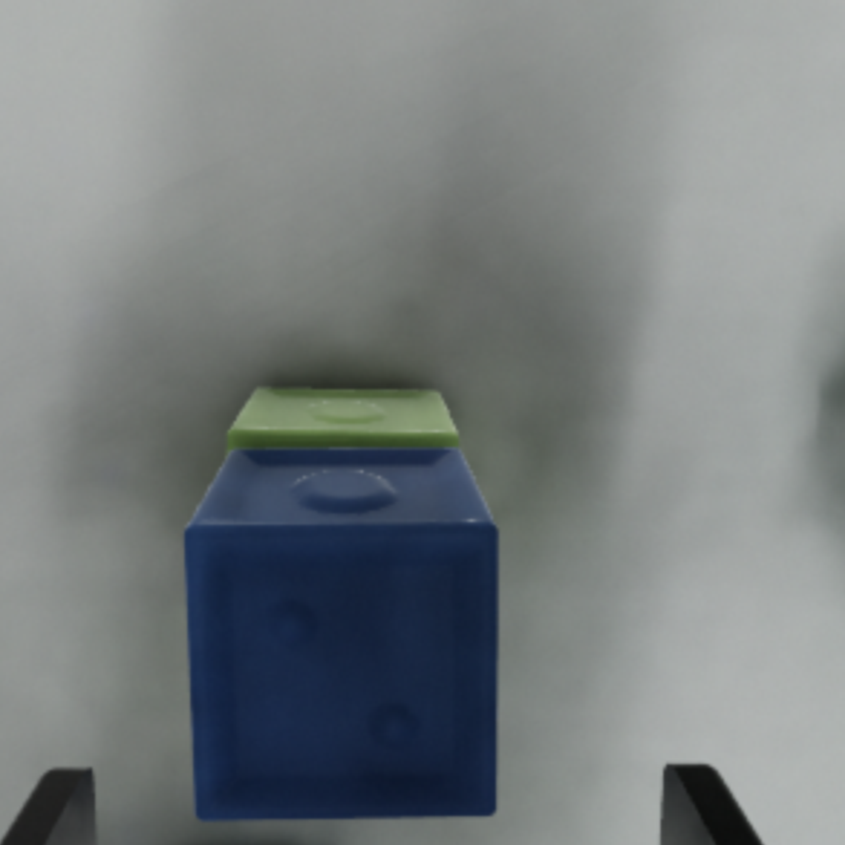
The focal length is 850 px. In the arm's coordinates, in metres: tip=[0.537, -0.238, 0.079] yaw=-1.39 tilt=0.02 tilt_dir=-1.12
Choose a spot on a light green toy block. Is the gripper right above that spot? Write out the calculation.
Light green toy block: pixel (284, 416)
Spot straight below the gripper: (377, 703)
Gap right in the image ≈ -0.022 m
Gap up in the image ≈ 0.035 m
Image right, in the arm's axes = (cos(yaw), sin(yaw)) = (cos(-1.39), sin(-1.39)) = (0.180, -0.984)
Image up, in the arm's axes = (-sin(yaw), cos(yaw)) = (0.984, 0.180)
Move = gap right * image right + gap up * image up = -0.022 * (0.180, -0.984) + 0.035 * (0.984, 0.180) = (0.030, 0.028) m
Target = tip + move = (0.537, -0.238) + (0.030, 0.028) = (0.567, -0.210) m
Length of the move = sqrt(0.030^2 + 0.028^2) = 0.041 m
Lined up (within 0.02 m)? 0.041 >= 0.02, so no
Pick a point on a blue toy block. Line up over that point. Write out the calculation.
Blue toy block: pixel (286, 635)
Spot straight below the gripper: (377, 703)
Gap right in the image ≈ -0.015 m
Gap up in the image ≈ 0.013 m
Image right, in the arm's axes = (cos(yaw), sin(yaw)) = (cos(-1.39), sin(-1.39)) = (0.180, -0.984)
Image up, in the arm's axes = (-sin(yaw), cos(yaw)) = (0.984, 0.180)
Move = gap right * image right + gap up * image up = -0.015 * (0.180, -0.984) + 0.013 * (0.984, 0.180) = (0.010, 0.017) m
Target = tip + move = (0.537, -0.238) + (0.010, 0.017) = (0.547, -0.221) m
Length of the move = sqrt(0.010^2 + 0.017^2) = 0.01972 m
Already lined up (within 0.02 m)? 0.01972 < 0.02, so yes
